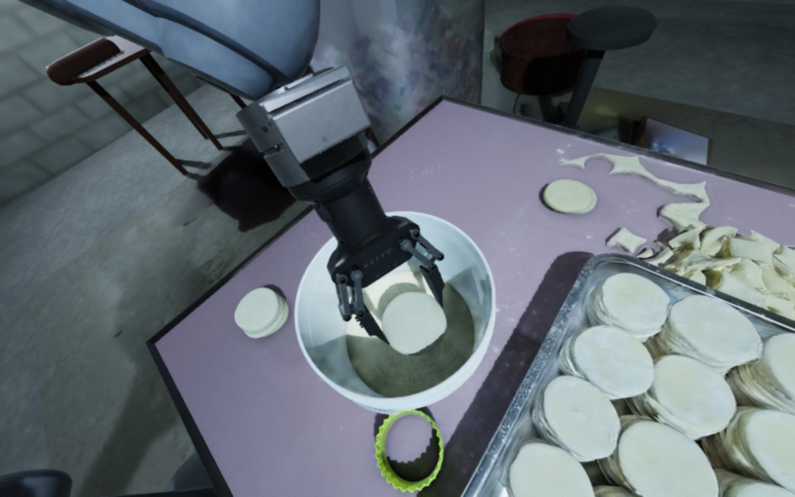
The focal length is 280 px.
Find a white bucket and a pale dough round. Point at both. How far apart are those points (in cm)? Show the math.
White bucket: pixel (320, 331), depth ≈ 31.3 cm
Pale dough round: pixel (421, 332), depth ≈ 30.7 cm
Gap across the image ≈ 11.3 cm
Depth gap = 31.3 - 30.7 = 0.6 cm
Distance = sqrt(gap across the image^2 + depth gap^2) = sqrt(11.3^2 + 0.6^2) = 11.3 cm
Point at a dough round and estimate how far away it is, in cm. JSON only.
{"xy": [711, 328], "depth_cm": 29.8}
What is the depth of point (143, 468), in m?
1.110
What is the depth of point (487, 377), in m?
0.372
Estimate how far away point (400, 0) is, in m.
1.097
